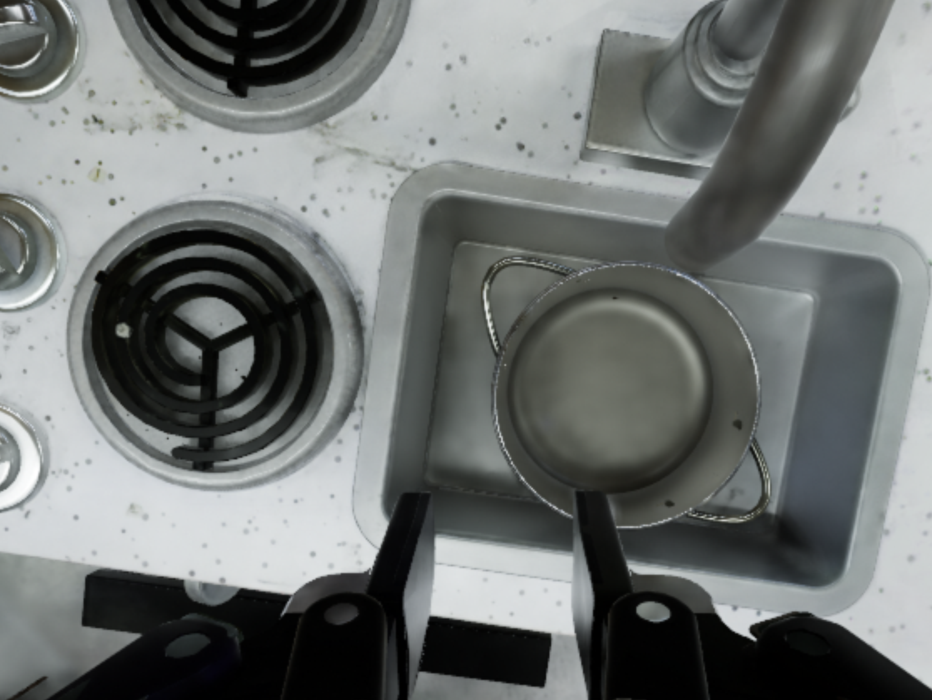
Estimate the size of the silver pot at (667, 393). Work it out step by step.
Physical size ≈ 13.2 cm
Edge pixels: (491, 398), (761, 381)
Apparent size = √((761 − 491)² + (398 − 381)²) = 271 px
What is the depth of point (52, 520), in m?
0.327
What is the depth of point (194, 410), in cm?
30.4
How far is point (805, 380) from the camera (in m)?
0.383
